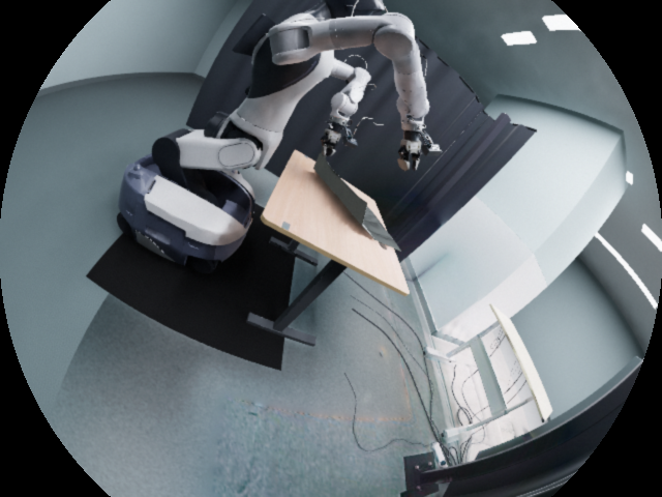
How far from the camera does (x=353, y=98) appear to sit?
0.799 m

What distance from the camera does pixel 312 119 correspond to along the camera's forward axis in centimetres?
186.3

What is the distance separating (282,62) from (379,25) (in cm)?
27.6

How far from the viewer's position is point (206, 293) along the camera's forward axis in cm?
96.4

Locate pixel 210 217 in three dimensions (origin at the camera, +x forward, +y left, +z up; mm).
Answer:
(849, 497, 126)

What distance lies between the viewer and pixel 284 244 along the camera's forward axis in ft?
5.095

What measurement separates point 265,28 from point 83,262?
1225 millimetres

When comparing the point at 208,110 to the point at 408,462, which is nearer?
the point at 408,462

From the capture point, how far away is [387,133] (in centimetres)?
187.4

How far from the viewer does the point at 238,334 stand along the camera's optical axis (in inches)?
36.54

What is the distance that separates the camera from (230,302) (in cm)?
101.7

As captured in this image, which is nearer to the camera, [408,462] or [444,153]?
[408,462]

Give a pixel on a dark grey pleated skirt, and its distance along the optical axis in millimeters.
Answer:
(354, 203), 868 millimeters

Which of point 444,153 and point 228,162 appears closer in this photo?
point 228,162

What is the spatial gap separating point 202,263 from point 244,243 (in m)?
0.408

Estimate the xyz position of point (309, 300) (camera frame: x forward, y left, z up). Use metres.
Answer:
(0.905, 0.086, -0.211)

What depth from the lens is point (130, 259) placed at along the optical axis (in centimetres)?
78.2

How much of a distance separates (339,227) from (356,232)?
92 mm
